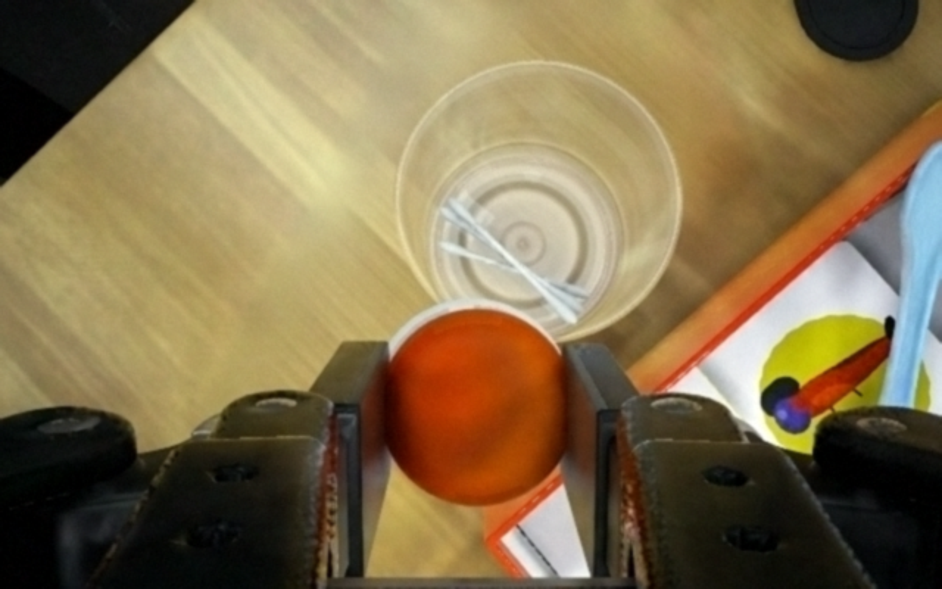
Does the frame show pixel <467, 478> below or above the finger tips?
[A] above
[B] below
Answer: B
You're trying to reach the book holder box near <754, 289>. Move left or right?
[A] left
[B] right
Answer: B
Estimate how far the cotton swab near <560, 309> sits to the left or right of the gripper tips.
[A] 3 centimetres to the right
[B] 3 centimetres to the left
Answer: A
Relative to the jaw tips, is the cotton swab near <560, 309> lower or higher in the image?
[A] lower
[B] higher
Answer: B
